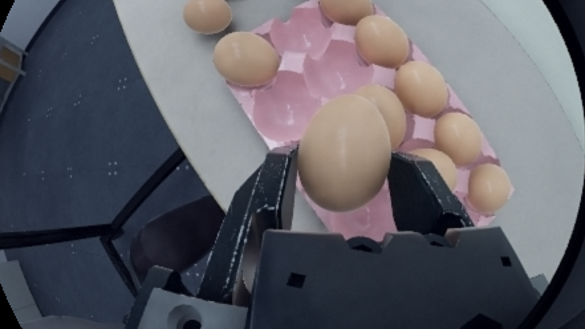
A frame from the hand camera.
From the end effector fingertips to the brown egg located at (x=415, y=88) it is 7.7 centimeters.
